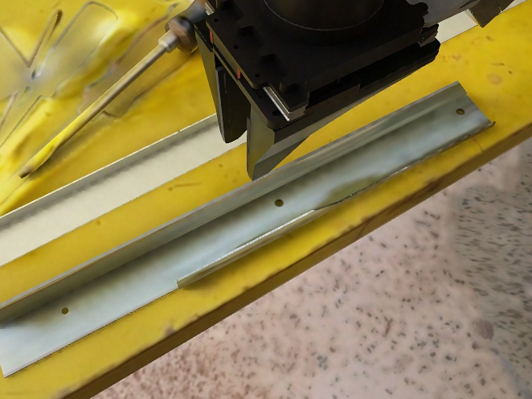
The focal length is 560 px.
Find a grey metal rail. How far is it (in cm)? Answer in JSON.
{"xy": [161, 252], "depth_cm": 37.2}
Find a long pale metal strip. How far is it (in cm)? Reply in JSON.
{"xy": [124, 175], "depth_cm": 40.4}
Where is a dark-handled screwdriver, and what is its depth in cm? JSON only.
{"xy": [182, 39], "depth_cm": 44.5}
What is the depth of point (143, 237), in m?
0.354
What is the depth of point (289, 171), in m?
0.384
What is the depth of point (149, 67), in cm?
44.0
